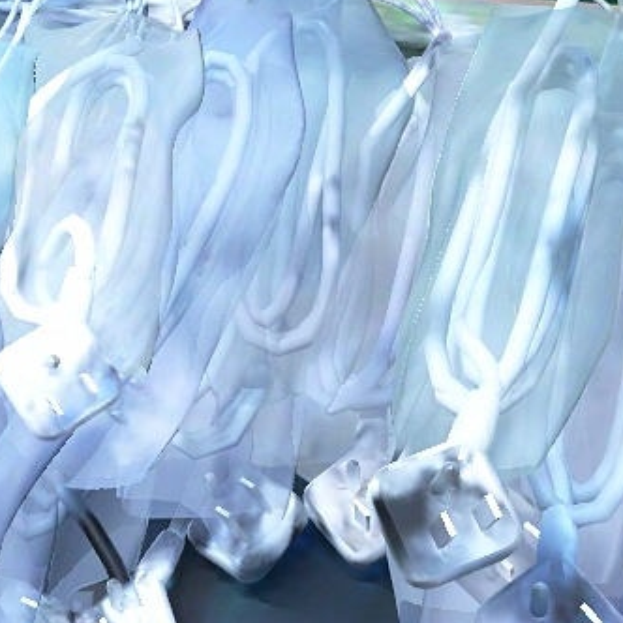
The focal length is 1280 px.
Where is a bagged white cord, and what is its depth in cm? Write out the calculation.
Pixel: (468, 318)
Edge pixels: (428, 226), (622, 270)
Size in pixels = √((622 − 428)² + (270 − 226)²) = 199 px
Real size ≈ 6.0 cm
Distance from the camera = focal length × real size ÷ size in pixels = 1280 × 6.0 ÷ 199 = 38.6 cm
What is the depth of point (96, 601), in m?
0.435
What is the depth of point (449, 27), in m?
0.581
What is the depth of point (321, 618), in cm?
43.2
